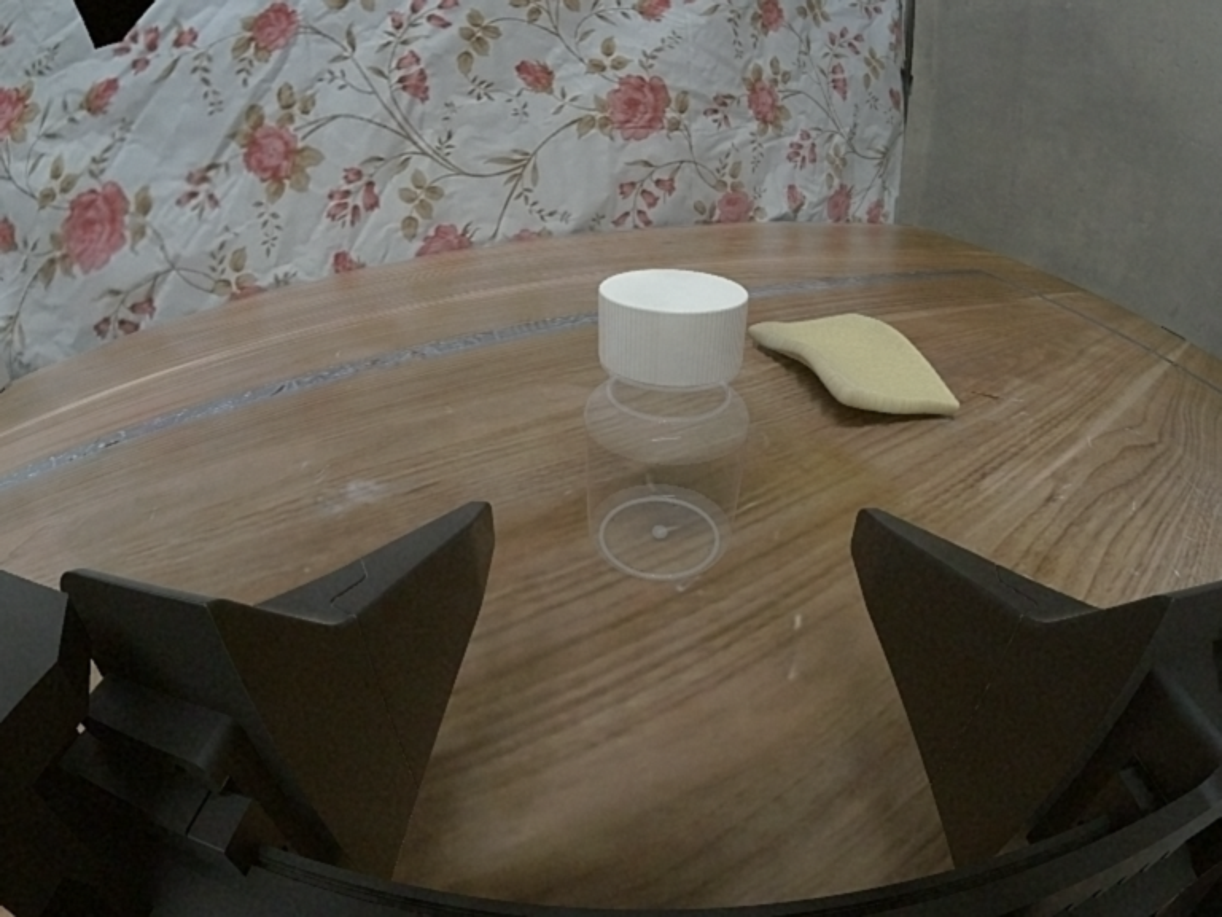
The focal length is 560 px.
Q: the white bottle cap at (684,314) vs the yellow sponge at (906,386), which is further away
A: That would be the yellow sponge.
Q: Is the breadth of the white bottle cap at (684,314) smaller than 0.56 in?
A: No
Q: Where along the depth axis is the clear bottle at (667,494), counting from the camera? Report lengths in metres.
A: About 0.14 m from the camera.
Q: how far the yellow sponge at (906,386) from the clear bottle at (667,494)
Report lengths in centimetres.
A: About 18 cm, straight-line.
